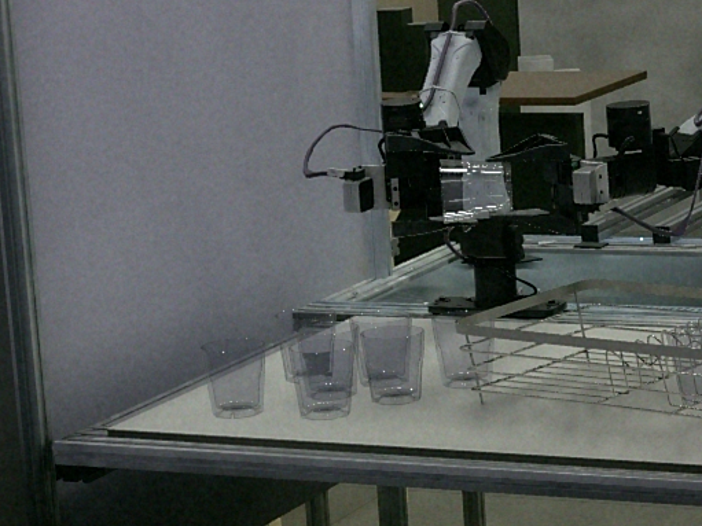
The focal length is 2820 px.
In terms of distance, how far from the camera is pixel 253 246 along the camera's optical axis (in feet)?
13.635

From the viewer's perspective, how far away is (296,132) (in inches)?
168.02

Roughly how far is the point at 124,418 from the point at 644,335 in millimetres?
755

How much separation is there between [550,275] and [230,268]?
0.620 meters

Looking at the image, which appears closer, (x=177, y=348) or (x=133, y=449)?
(x=133, y=449)

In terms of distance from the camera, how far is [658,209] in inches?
193.77

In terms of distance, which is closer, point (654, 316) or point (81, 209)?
point (81, 209)

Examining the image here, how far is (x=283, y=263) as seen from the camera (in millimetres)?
4242

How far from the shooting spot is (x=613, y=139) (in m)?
3.625

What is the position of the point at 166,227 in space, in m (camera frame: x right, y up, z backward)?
(-0.257, 0.050, -3.930)

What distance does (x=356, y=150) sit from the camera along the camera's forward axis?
445.1cm

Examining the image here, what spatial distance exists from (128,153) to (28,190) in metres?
0.295

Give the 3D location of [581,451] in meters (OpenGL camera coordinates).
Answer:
(0.273, -0.222, -3.327)

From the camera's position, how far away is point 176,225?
12.972ft

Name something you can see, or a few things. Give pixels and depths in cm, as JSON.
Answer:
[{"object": "clear cup", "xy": [481, 198], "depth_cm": 360.8}, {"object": "wire dish rack", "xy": [658, 350], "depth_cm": 334.9}]

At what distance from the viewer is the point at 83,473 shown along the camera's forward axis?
11.862 ft

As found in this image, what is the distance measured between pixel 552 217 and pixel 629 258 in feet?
3.235

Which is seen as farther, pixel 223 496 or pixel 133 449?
pixel 223 496
